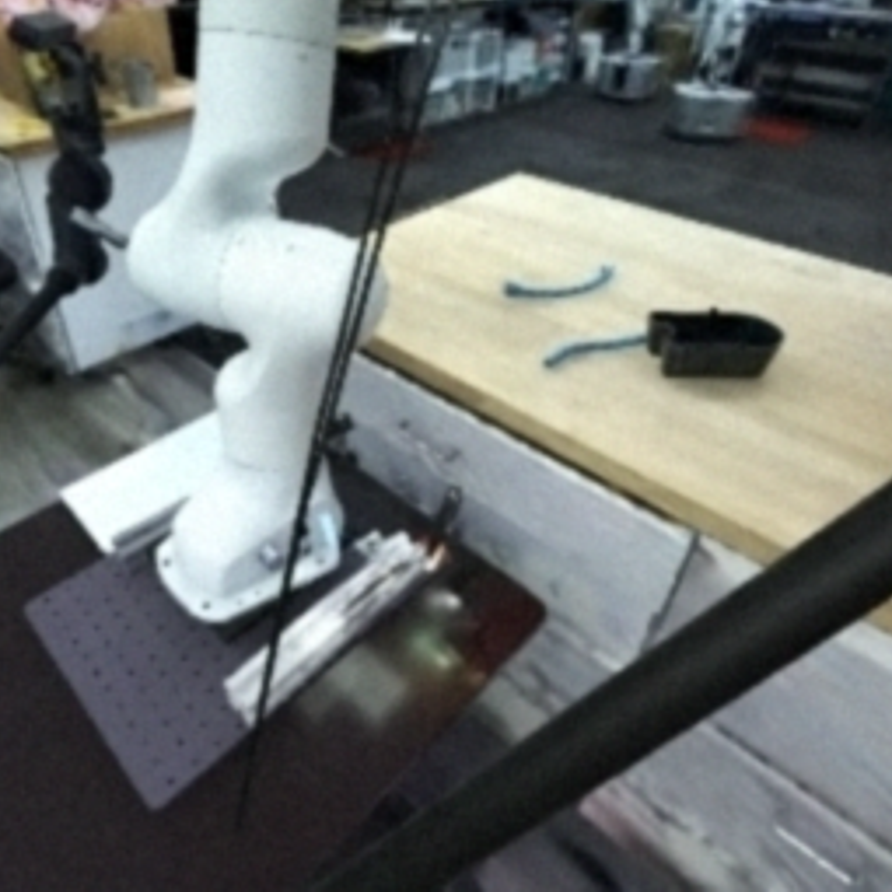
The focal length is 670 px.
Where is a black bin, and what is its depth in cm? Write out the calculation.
Pixel: (750, 351)
Endpoints: (648, 342), (782, 342)
Apparent size = 782 - 648 = 134 px
True size ≈ 18.4 cm
Depth = focal length * true size / apparent size = 670 * 18.4 / 134 = 92.0 cm
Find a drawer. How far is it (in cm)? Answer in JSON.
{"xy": [491, 470], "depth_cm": 96.2}
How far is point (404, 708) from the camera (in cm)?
69.5
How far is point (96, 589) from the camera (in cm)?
79.5
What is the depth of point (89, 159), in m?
0.916
